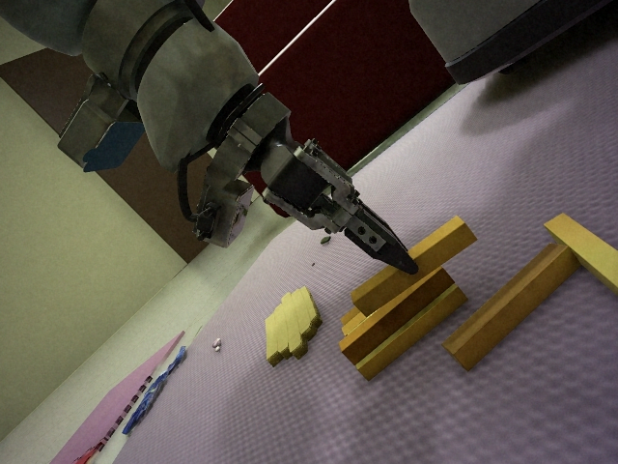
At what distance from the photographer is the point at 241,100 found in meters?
0.232

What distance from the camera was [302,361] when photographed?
40.4 cm

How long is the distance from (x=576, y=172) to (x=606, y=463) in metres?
0.251

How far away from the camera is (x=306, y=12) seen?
5.148 ft

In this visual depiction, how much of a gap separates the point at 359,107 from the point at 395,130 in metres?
0.132

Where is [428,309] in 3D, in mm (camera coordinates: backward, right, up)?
(-292, 93, -61)

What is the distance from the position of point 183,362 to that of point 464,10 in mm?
781

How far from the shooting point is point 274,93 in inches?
44.08

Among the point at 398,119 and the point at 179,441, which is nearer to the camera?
the point at 179,441

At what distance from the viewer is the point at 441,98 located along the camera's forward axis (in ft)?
3.508

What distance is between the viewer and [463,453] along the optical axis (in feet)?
0.652

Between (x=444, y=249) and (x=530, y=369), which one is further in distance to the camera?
(x=444, y=249)

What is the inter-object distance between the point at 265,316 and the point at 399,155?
0.483m

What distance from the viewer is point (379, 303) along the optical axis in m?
0.279

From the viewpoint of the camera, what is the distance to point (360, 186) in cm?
88.3

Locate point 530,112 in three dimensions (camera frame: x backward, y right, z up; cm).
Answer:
(-50.6, 29.9, 16.1)

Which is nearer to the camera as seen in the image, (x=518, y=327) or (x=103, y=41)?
(x=103, y=41)
